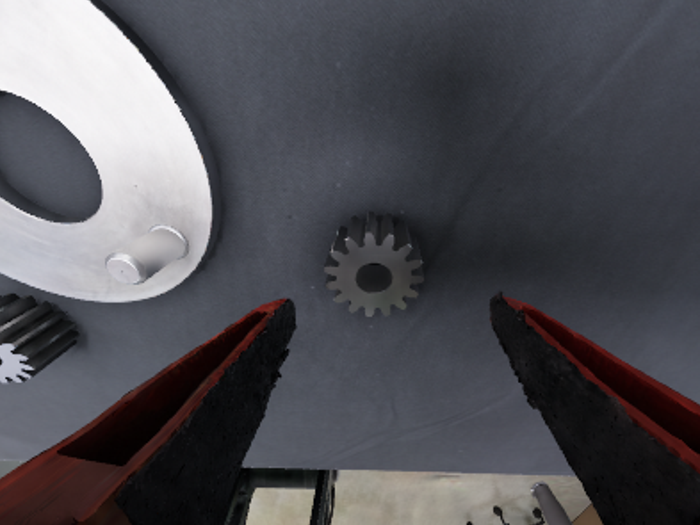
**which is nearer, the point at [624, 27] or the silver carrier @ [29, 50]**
The point at [624, 27]

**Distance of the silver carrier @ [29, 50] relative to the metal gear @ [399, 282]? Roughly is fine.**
6 inches

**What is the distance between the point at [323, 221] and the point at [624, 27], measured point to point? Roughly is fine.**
5 inches

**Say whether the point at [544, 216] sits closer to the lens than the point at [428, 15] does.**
No

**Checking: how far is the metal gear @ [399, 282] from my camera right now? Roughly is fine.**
4 inches

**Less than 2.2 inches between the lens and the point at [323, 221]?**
No

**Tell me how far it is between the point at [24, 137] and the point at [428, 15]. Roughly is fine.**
7 inches

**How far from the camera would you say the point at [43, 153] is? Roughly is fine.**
5 inches

